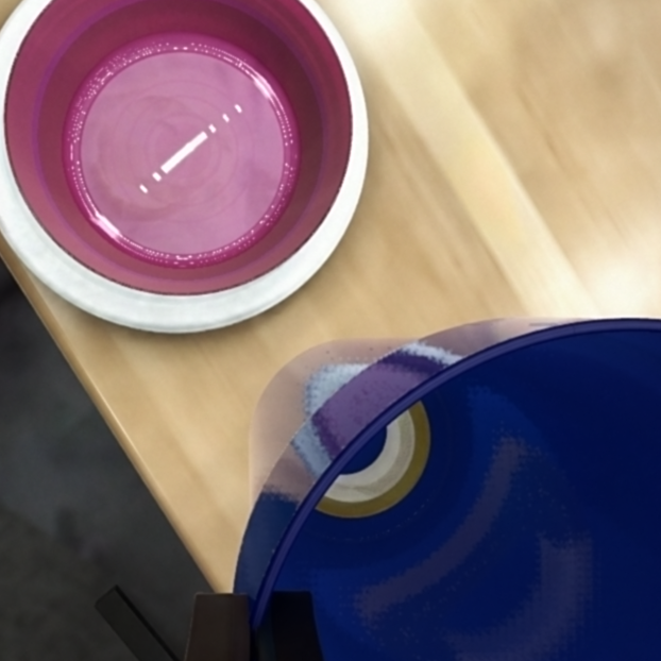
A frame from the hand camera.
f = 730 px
* **the pink bowl at (156,30) distance from lens:** 281mm
* **the pink bowl at (156,30) → the spot at pixel (565,89) length:** 179mm
* **the spot at pixel (565,89) range from camera:** 333mm
